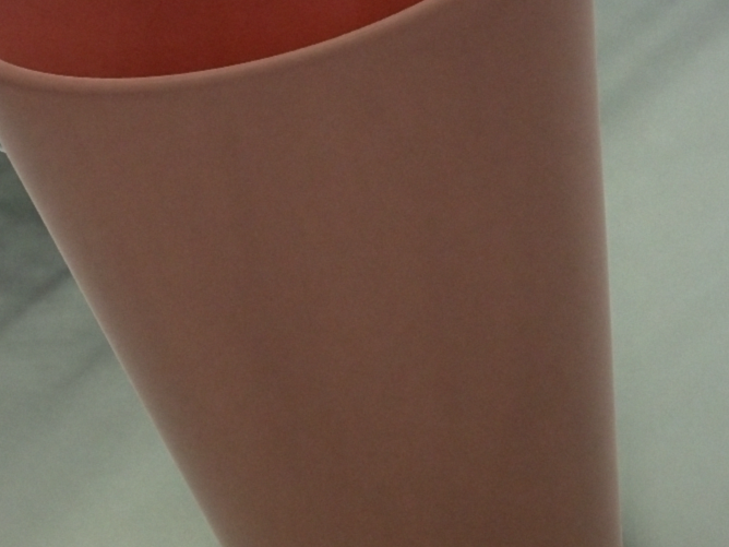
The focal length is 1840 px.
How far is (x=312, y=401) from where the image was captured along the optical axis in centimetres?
24.3

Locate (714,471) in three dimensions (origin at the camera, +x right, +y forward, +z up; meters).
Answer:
(0.061, 0.325, -0.035)

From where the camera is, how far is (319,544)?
0.866 ft

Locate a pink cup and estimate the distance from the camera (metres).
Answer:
(300, 0), 0.293 metres

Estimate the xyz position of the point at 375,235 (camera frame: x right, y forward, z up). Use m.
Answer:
(0.001, 0.226, 0.005)

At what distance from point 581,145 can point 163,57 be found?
76 mm

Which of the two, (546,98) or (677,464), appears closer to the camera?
(546,98)

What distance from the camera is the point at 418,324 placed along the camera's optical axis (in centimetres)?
23.7

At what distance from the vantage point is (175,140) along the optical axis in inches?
8.46

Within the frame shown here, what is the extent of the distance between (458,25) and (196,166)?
0.114 ft

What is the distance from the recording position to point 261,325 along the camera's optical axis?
0.23 metres

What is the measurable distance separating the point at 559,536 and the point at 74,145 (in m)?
0.10

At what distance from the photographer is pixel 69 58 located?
27.4 cm

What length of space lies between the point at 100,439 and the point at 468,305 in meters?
0.15

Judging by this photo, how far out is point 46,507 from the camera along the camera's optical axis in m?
0.36

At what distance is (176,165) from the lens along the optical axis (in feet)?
0.71

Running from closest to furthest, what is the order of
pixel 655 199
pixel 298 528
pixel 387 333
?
pixel 387 333 < pixel 298 528 < pixel 655 199

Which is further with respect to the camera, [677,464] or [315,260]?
[677,464]
